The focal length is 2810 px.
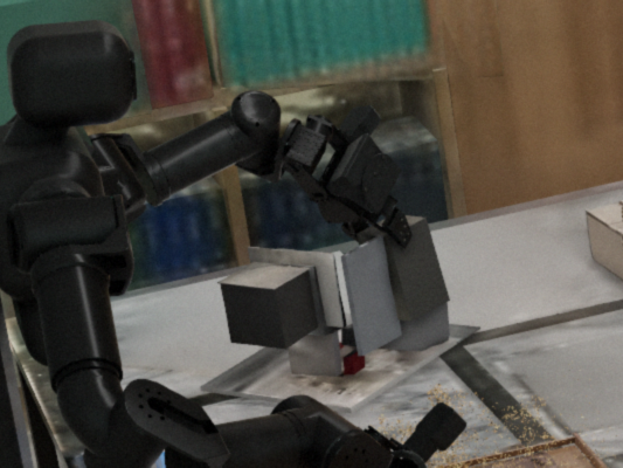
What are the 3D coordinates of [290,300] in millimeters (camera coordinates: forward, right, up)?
(4235, -32, -100)

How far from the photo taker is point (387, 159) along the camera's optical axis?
422.6 centimetres

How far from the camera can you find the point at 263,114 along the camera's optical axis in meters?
4.183

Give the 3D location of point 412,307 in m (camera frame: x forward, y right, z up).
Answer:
(4.314, 0.154, -0.112)

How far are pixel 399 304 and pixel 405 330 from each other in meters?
0.052

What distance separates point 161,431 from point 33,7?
96.57 inches

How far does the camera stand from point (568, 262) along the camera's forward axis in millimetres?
4699

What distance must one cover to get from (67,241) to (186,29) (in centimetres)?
225.7

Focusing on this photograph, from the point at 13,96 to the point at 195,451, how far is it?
0.599 metres

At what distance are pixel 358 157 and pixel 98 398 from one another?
106.6 centimetres

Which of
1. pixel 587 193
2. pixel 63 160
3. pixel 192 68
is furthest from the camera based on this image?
pixel 192 68

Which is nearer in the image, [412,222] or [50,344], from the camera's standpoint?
[50,344]

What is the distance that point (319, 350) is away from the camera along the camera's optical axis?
14.183ft

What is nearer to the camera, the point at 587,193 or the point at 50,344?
the point at 50,344

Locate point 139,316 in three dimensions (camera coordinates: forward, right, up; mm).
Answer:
(4775, -292, -140)

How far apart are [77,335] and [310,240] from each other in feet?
8.287

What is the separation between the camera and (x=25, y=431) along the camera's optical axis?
3.760 metres

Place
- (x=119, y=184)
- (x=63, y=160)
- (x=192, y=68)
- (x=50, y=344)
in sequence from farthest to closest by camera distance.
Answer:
(x=192, y=68) > (x=119, y=184) > (x=63, y=160) > (x=50, y=344)

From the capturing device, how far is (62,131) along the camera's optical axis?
357.7cm

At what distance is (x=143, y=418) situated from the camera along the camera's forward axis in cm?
317.2

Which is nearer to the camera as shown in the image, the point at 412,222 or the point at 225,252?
the point at 412,222

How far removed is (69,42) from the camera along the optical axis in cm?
351.1

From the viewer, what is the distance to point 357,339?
427.1 centimetres
